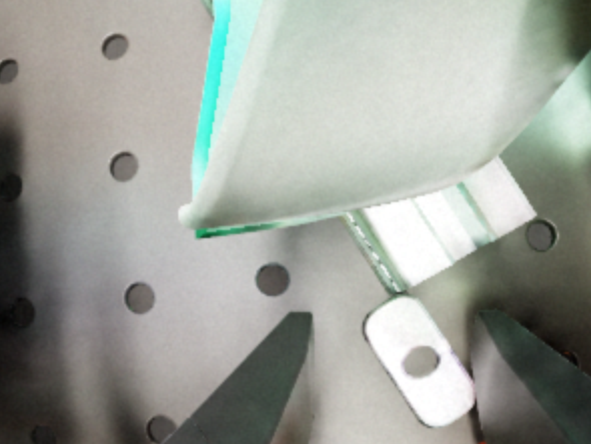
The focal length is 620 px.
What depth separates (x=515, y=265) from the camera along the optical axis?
0.363 ft

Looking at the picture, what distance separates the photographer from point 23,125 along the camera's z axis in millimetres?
120

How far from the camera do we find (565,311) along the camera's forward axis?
0.109m

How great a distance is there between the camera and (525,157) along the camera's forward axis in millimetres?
113

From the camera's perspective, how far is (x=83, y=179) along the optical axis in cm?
11.8

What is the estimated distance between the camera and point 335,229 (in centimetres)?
11.4

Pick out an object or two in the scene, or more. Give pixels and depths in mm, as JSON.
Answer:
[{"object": "flat metal plate", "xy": [427, 395], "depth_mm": 104}]

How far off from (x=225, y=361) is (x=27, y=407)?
4.3cm

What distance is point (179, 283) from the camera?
114mm

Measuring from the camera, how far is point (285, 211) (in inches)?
2.42

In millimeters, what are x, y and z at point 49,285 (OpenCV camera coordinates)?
(-49, 13, 116)

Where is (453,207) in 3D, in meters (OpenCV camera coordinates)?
(0.025, -0.002, 0.095)
